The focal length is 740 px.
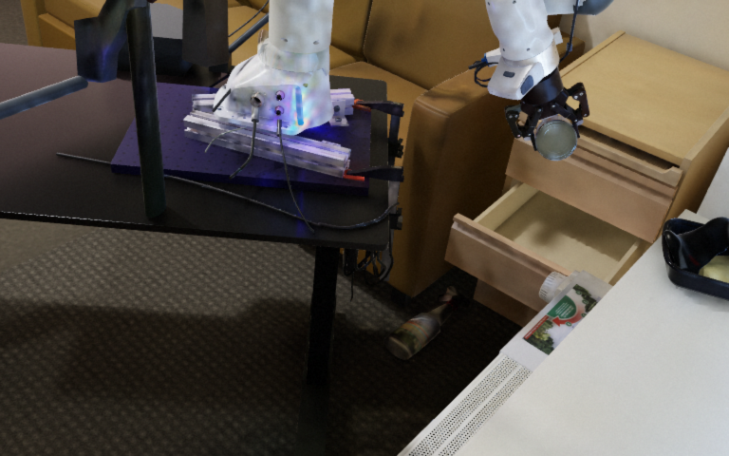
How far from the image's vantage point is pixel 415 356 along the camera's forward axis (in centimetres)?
204.2

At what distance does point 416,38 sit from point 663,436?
1642mm

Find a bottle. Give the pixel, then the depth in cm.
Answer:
(420,331), 204.5 cm

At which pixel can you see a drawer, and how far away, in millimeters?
(614,203), 1697 millimeters

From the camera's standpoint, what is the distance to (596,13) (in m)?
1.179

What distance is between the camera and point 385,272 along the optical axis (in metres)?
1.462

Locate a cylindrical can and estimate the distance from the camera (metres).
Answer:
(551, 142), 1.340 metres

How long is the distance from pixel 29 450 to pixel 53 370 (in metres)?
0.239

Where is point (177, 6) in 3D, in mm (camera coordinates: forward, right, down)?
(2629, -664, -785)

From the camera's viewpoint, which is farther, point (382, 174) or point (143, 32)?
point (382, 174)

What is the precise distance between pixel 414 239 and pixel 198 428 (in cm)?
71.1

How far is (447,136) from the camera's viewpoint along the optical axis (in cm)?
174.2

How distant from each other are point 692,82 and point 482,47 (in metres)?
0.595

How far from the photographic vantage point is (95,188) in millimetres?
1273

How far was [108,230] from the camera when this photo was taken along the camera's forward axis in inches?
91.72

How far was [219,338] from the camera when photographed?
2.023m

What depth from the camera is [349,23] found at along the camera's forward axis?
8.123ft

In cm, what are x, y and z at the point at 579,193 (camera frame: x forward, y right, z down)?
(174.2, 50.4, -8.1)

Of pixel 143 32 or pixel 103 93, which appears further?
pixel 103 93

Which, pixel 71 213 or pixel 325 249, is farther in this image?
pixel 325 249
